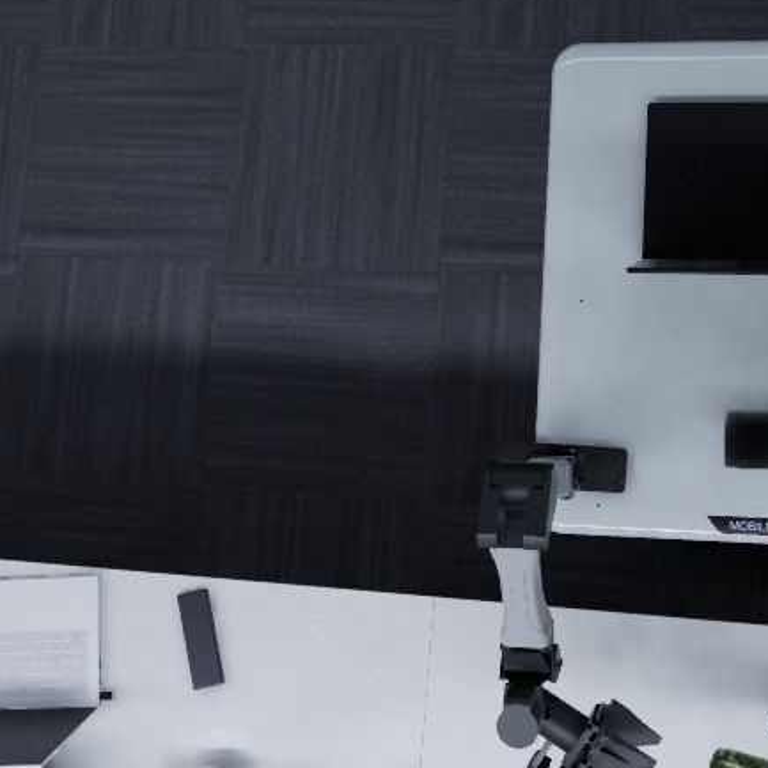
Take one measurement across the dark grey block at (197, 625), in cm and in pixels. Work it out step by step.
Real size ~ 15.5 cm
Edge pixels: (191, 590), (209, 686)
Apparent size = sqrt((209 - 191)**2 + (686 - 590)**2) = 98 px
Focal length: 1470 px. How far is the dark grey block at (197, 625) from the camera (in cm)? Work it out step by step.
Depth = focal length * real size / apparent size = 1470 * 15.5 / 98 = 232.5 cm
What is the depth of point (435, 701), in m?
2.310
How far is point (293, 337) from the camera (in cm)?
323.6
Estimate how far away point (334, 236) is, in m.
3.250
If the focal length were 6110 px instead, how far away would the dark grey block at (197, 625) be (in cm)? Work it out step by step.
Depth = focal length * real size / apparent size = 6110 * 15.5 / 98 = 966.4 cm
